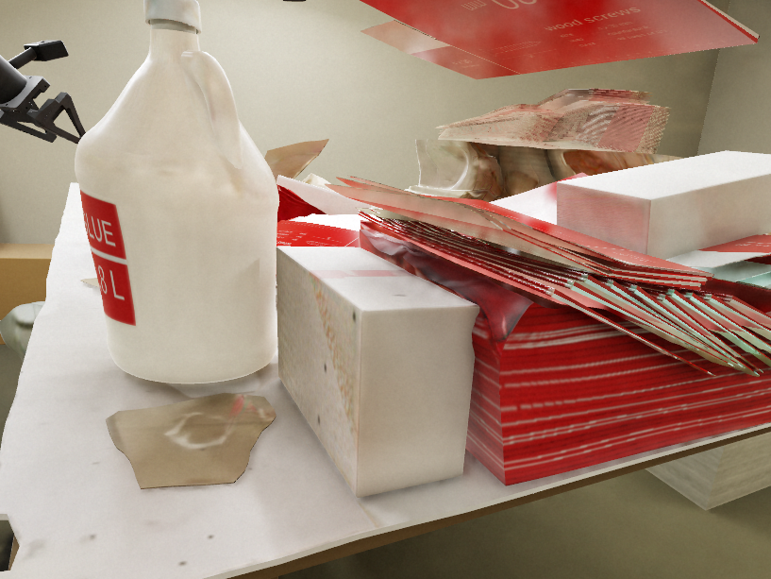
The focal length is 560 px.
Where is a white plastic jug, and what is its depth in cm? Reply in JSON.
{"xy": [159, 254], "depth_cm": 44.1}
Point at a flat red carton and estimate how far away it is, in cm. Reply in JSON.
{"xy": [745, 250], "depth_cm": 45.4}
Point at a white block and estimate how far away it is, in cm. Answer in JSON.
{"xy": [633, 211], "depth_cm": 45.6}
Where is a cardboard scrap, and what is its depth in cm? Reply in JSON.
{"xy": [214, 427], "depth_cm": 42.6}
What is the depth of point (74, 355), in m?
0.54
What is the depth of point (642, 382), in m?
0.41
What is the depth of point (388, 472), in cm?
36.1
